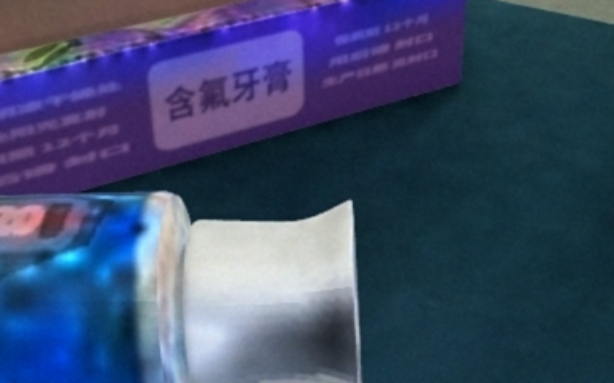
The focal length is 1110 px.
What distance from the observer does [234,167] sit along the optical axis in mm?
332

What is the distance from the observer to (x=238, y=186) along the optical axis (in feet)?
1.059

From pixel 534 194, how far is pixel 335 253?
0.180 m

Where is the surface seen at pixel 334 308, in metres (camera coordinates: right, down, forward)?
(0.004, 0.016, 0.148)

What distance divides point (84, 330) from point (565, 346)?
5.84 inches

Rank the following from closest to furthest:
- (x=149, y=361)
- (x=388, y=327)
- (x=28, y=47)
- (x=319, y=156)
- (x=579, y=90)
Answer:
1. (x=149, y=361)
2. (x=388, y=327)
3. (x=28, y=47)
4. (x=319, y=156)
5. (x=579, y=90)

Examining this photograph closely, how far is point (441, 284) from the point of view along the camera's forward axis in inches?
11.12

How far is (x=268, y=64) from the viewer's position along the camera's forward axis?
334mm

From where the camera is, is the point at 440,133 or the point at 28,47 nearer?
the point at 28,47

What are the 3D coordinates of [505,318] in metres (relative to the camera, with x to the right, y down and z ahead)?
(0.049, 0.031, 0.271)

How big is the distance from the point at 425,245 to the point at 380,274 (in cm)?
1.8

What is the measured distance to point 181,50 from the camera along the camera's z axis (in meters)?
0.316

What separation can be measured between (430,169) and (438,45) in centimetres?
5.4

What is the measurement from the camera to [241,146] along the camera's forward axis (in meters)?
0.342

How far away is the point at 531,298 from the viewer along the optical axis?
0.909ft

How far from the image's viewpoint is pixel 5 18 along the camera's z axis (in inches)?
11.64

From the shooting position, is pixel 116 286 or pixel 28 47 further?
pixel 28 47

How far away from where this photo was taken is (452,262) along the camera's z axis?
291 millimetres

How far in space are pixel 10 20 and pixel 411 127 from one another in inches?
5.00

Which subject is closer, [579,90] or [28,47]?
[28,47]

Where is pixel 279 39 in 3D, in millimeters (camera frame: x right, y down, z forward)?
(-8, -45, 332)

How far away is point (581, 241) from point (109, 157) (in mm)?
135

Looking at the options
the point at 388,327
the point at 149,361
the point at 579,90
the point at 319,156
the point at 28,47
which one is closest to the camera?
the point at 149,361
